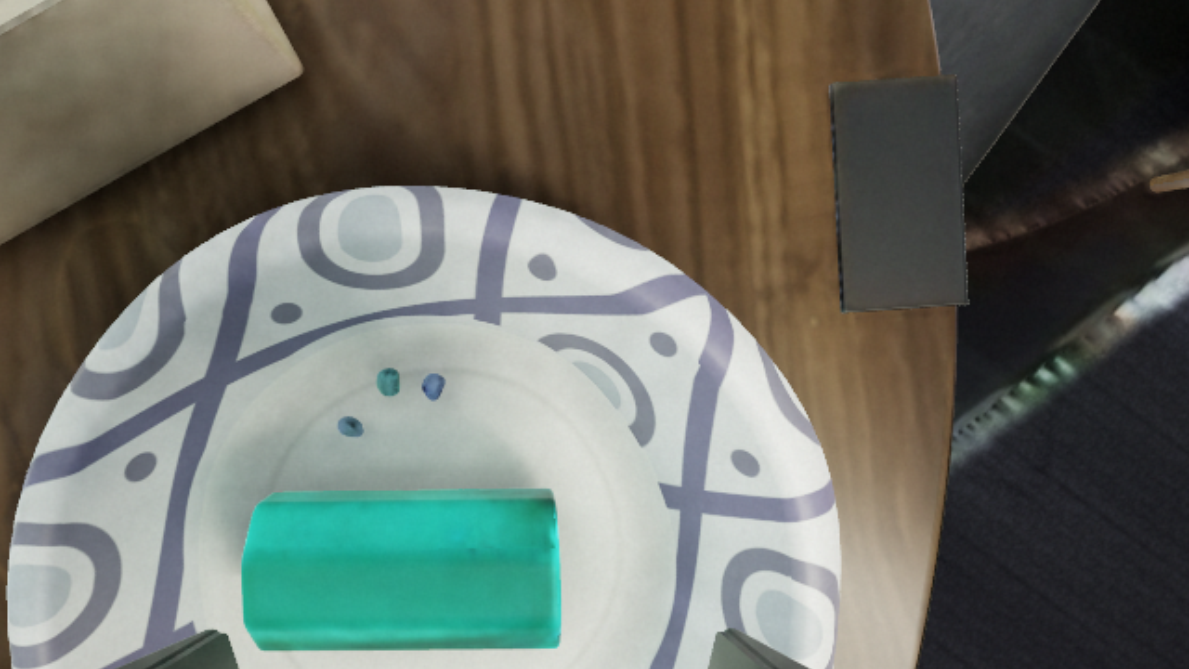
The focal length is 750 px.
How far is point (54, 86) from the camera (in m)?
0.124
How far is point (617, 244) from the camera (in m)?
0.132
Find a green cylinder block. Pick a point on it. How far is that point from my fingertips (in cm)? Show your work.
Where the fingertips would meet: at (472, 651), depth ~ 10.7 cm
Green cylinder block: at (452, 573), depth ~ 13.9 cm
Ahead = object depth - fingertip depth = 13.9 - 10.7 = 3.2 cm
Right of the fingertips ~ -0.6 cm
Down from the fingertips ~ -0.1 cm
Total distance = sqrt(ahead**2 + right**2 + down**2) = sqrt(3.2**2 + (-0.6)**2 + (-0.1)**2) = 3.3 cm
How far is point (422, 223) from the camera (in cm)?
13.0
